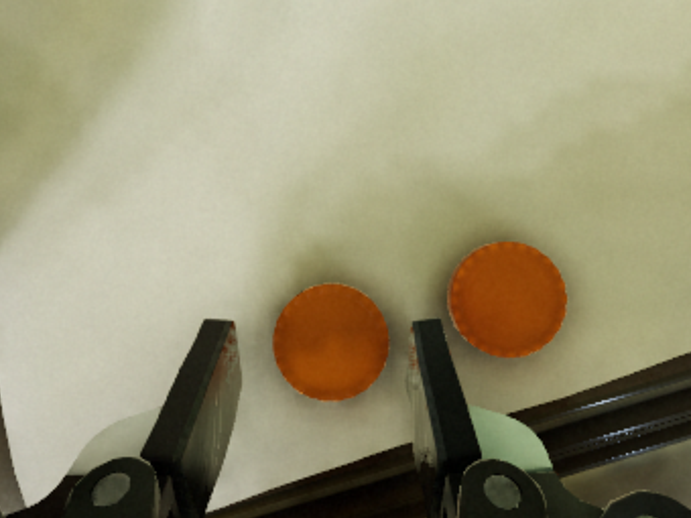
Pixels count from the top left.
What distance separates the orange disc at column 326, row 362 from the camera?
123 millimetres
How much distance separates the camera from point column 586, row 242?
128 millimetres
Please report the distance between the lens and point column 608, row 90.
127 millimetres
How far from point column 586, row 242 is the orange disc at column 326, row 362?
83 millimetres
Compare the depth of point column 665, row 480 and point column 259, row 175; which is closer to the camera?
Point column 259, row 175
What's the camera's distance to point column 120, row 63?
129 millimetres
the depth at point column 525, row 301?
123 millimetres
